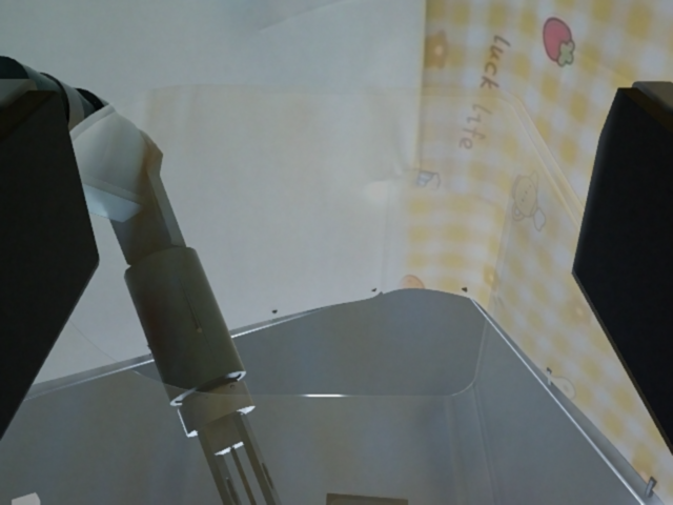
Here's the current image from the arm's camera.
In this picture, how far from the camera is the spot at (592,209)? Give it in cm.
That's 7.3 centimeters.
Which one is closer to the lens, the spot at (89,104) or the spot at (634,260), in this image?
Should be the spot at (634,260).
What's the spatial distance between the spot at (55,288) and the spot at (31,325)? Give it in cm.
It's about 0.6 centimeters.
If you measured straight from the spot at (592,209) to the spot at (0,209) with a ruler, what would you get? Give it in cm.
Around 6.2 centimeters, point to point.
